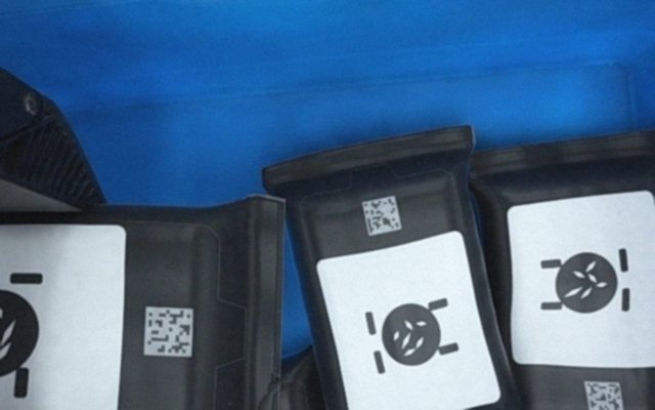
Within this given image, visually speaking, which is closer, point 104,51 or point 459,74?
point 104,51

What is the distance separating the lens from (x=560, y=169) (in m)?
0.242

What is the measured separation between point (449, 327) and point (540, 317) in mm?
38

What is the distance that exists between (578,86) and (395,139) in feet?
0.285

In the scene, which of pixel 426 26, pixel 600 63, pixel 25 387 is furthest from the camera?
pixel 600 63

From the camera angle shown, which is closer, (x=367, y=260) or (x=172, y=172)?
(x=367, y=260)

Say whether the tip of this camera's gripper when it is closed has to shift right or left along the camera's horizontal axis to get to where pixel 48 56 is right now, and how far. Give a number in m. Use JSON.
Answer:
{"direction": "left", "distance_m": 0.024}

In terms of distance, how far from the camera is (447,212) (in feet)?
0.730

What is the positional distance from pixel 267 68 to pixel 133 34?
54 millimetres

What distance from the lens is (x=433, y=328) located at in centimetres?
22.3

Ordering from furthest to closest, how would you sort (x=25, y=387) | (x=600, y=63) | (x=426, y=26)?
1. (x=600, y=63)
2. (x=426, y=26)
3. (x=25, y=387)

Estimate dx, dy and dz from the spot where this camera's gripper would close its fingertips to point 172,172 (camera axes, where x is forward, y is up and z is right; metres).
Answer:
(0.081, 0.052, 0.010)

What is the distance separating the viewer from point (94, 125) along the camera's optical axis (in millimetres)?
272

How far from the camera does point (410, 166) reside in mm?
233

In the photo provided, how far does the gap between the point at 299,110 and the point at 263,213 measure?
0.317 feet

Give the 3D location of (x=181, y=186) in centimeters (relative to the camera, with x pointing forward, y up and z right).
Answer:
(26.9, 0.8, -6.4)

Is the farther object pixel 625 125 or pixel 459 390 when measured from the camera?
pixel 625 125

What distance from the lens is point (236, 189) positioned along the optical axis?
26.8 cm

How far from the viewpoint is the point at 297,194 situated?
230 millimetres

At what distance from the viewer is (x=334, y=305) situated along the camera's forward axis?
222 mm

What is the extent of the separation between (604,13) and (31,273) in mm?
207

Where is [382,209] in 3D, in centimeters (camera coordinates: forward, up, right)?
(22.4, -0.2, 2.0)

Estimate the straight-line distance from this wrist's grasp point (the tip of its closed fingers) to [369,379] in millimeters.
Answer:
103

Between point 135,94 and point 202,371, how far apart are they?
0.145 m

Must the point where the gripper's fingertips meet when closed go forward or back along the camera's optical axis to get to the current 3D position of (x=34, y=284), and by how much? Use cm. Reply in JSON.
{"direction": "back", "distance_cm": 2.9}

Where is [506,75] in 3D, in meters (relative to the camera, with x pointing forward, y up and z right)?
(0.262, 0.056, 0.077)

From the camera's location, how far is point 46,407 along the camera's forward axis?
154 mm
